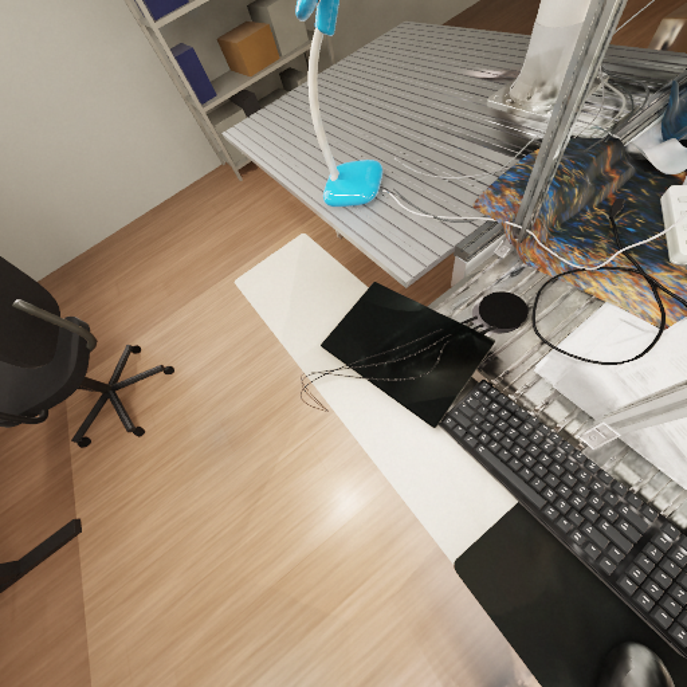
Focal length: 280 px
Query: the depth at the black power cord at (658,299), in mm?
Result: About 533 mm.
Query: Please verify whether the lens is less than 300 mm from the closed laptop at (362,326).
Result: Nope.
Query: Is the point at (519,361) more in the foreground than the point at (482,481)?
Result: Nope.
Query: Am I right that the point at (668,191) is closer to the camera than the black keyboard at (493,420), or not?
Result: Nope.
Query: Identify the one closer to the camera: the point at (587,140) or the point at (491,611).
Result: The point at (491,611).
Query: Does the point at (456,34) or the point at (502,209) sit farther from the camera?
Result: The point at (456,34).
